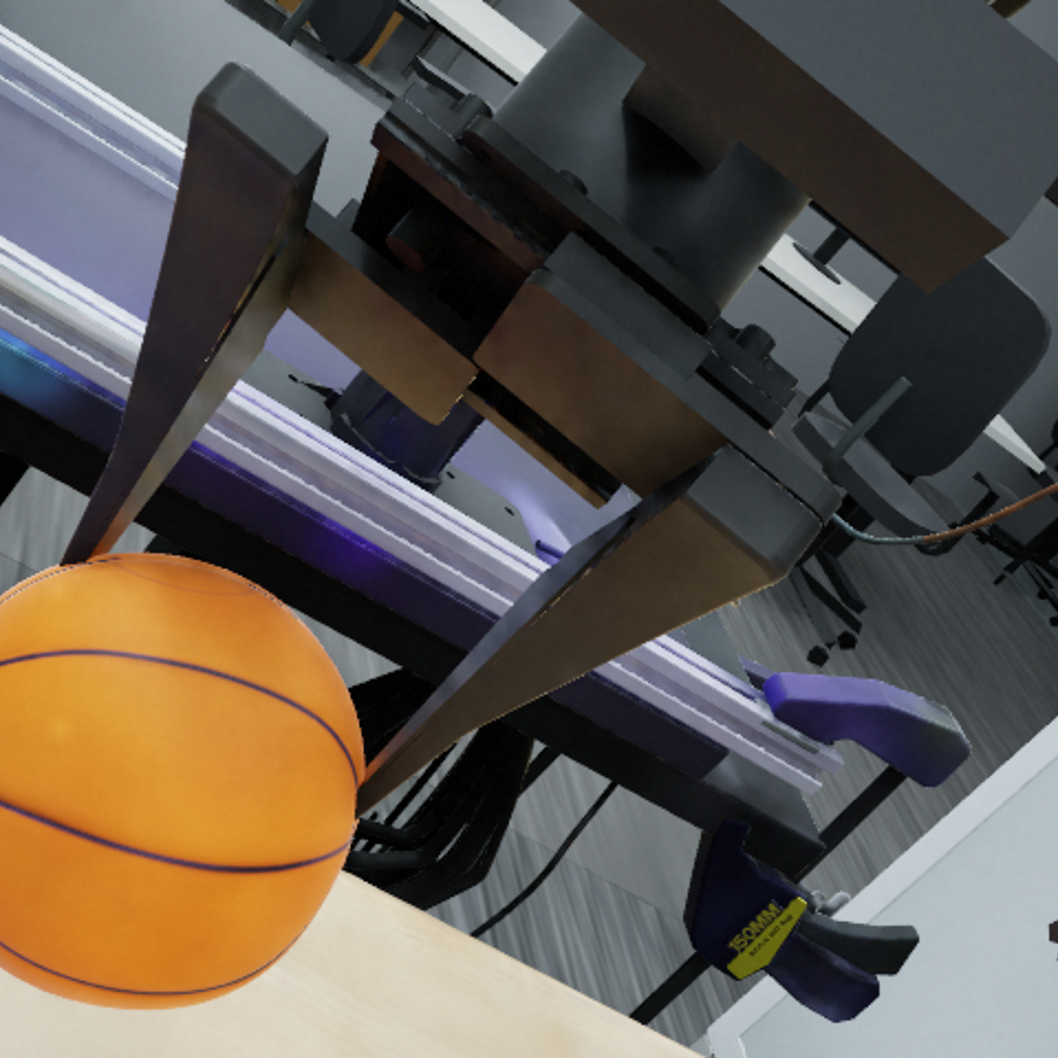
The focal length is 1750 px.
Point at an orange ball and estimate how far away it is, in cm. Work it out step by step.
Pixel: (87, 783)
Opposite edges: (31, 985), (236, 575)
Size in the image = sqrt((236 - 31)^2 + (985 - 575)^2) = 458 px
Physical size: about 8.4 cm
Distance = focal length * physical size / size in the image = 1750 * 8.4 / 458 = 32.1 cm
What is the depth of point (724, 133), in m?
0.29
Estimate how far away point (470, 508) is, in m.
0.88
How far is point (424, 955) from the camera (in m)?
0.55
